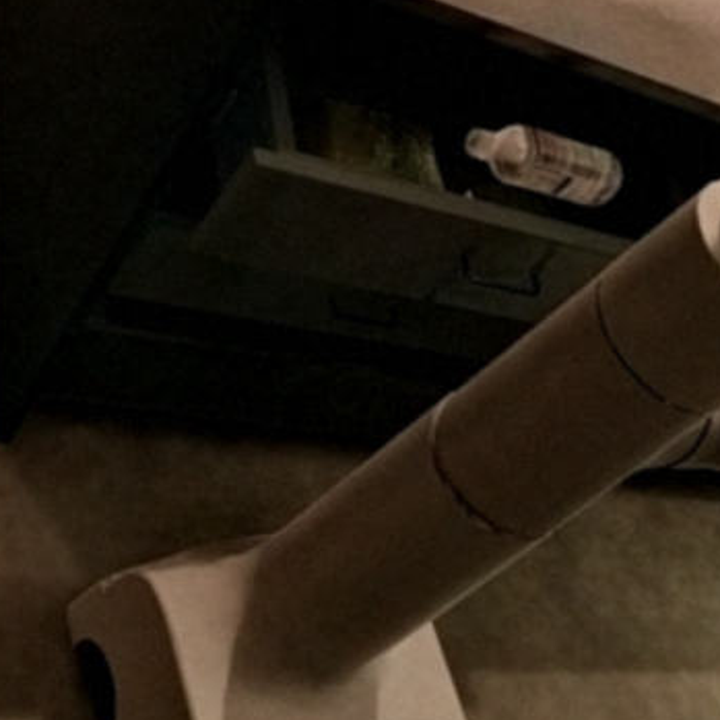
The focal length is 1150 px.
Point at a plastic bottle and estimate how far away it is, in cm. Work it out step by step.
Position in the image: (525, 161)
Edges: (544, 193), (560, 136)
Size in pixels = √((560 − 544)² + (193 − 136)²) = 59 px
True size ≈ 6.7 cm
Depth = focal length × true size / size in pixels = 1150 × 6.7 / 59 = 130.6 cm
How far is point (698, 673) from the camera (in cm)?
200.2
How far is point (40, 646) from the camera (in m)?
1.428
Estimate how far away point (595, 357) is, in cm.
86.1
